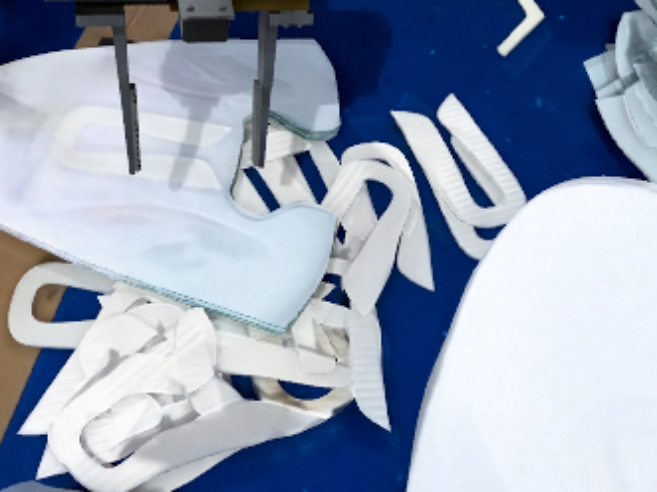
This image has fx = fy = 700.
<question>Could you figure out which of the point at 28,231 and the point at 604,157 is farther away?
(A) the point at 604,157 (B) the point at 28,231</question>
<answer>A</answer>
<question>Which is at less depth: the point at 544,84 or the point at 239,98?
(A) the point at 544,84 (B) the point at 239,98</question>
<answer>B</answer>
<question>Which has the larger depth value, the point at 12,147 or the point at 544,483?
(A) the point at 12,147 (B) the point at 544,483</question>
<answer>A</answer>
